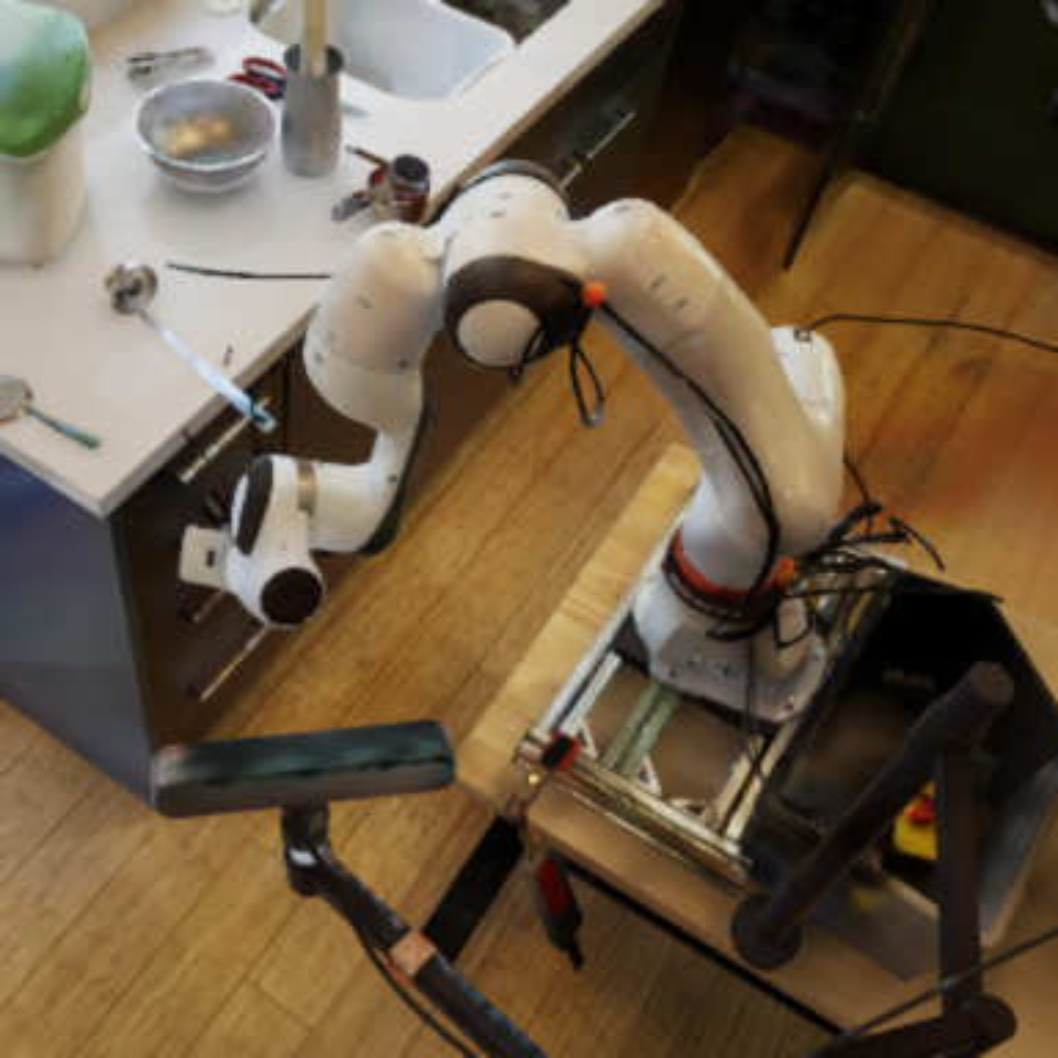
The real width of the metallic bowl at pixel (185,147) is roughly 0.6 feet.
